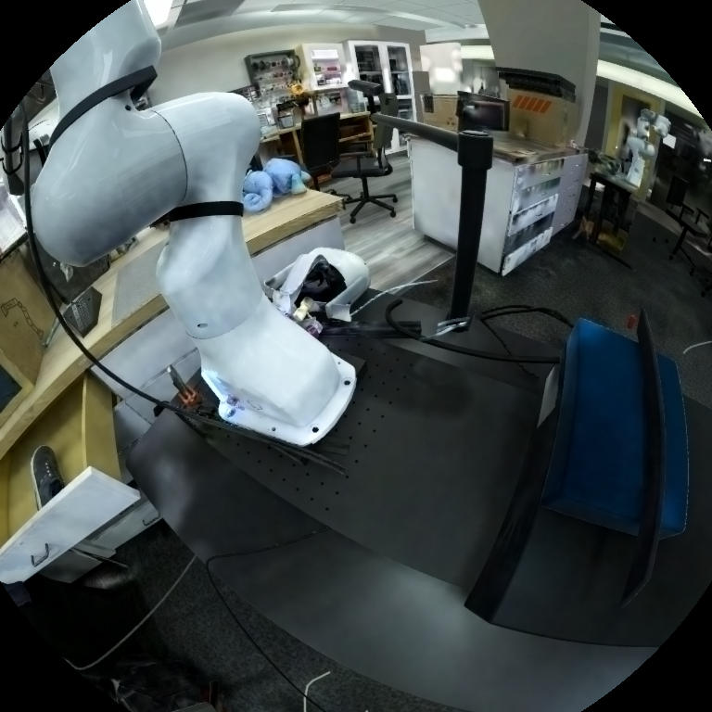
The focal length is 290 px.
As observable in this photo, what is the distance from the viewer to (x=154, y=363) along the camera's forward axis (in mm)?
632

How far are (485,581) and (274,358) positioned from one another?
352 mm

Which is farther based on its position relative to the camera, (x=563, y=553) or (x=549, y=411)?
(x=549, y=411)

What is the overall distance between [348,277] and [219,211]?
0.320 meters

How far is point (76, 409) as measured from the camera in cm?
58.2

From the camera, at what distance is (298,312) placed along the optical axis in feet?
1.316

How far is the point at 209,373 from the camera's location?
1.098 ft

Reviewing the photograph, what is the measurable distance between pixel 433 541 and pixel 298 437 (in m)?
0.216

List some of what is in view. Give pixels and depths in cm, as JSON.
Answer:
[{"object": "blue plush toy", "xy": [280, 178], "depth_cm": 72.6}, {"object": "black curved strip", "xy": [652, 481], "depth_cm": 14.2}, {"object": "drawer", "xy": [144, 516], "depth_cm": 84.3}, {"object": "blue case", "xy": [601, 415], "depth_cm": 20.6}]

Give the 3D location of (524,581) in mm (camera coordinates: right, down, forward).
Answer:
(149, 199, 171)

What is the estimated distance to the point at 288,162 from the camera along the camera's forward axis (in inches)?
29.51

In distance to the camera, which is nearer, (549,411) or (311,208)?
(549,411)

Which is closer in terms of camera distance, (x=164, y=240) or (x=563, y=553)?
(x=563, y=553)

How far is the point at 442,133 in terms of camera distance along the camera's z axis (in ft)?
1.060

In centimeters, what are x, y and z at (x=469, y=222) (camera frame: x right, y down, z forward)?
(15.5, -18.2, 34.8)

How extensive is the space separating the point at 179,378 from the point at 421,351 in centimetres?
44.4

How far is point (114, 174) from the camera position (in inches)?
4.92

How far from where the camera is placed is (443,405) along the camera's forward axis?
41.0cm
